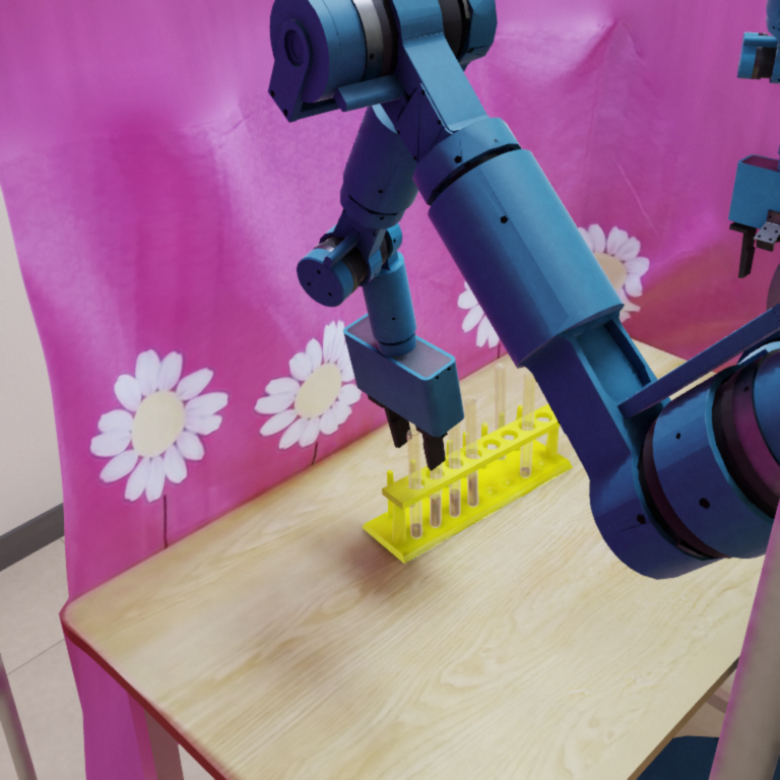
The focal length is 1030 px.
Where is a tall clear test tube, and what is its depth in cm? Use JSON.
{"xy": [525, 425], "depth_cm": 134.3}
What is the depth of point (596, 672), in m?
1.105
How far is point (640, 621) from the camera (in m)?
1.169
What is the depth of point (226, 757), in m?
1.016
